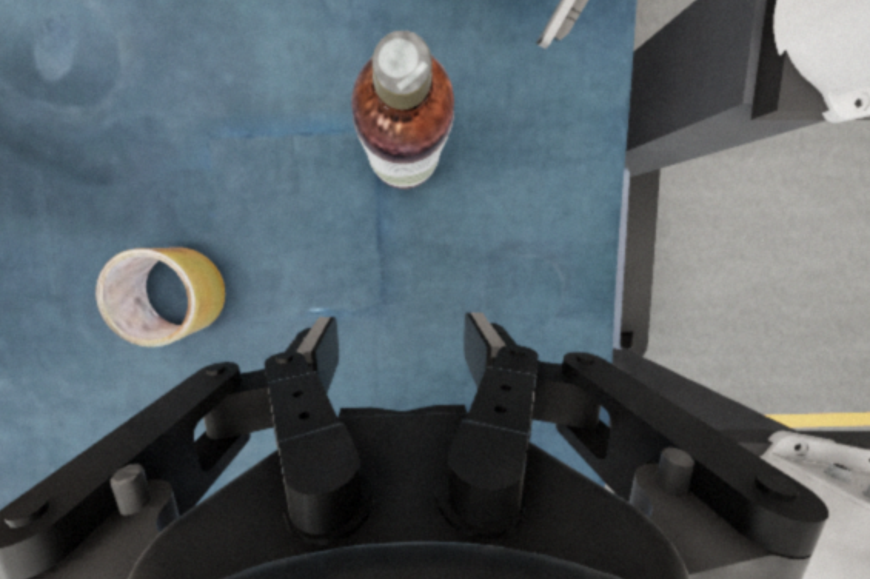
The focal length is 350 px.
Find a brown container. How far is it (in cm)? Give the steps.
Pixel: (408, 160)
Endpoints: (354, 124), (452, 121)
Apparent size = sqrt((452 - 354)^2 + (124 - 121)^2) = 98 px
Real size: about 6.1 cm
Depth = focal length * real size / apparent size = 350 * 6.1 / 98 = 21.8 cm
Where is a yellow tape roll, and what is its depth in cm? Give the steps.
Pixel: (131, 270)
Endpoints: (160, 248), (160, 346)
Apparent size = 346 - 248 = 98 px
Real size: about 9.0 cm
Depth = focal length * real size / apparent size = 350 * 9.0 / 98 = 32.1 cm
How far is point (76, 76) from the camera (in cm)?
34.4
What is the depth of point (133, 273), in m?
0.348
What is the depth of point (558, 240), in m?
0.365
